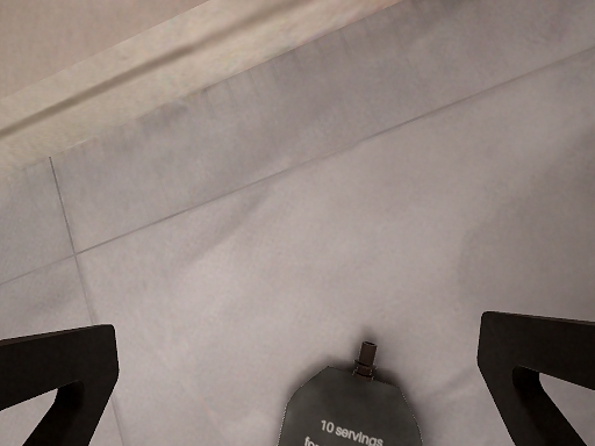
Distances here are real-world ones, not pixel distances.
**How far do you reckon point column 537, row 355 is from point column 348, row 432? Tell me briefly.**
It's about 220 millimetres.

**I'd like to know which is nearer the camera: point column 378, row 431 or point column 537, row 355. Tell me briefly.**
Going with point column 537, row 355.

**How far apart, point to point, are point column 378, row 431 and point column 93, row 417? Tell me briefly.**
221 millimetres

**430 millimetres: is point column 416, row 429 farther than that from the camera? Yes or no?**
no

**Give me the range from the camera to point column 317, row 373. Tell me briefly.**
Roughly 270 millimetres from the viewpoint.

**Find the distance between point column 348, row 432 and the camera. Tell me briefly.**
Estimated at 256 millimetres.

**distance from camera to point column 521, row 419? Tell me briefly.**
Its depth is about 75 millimetres.

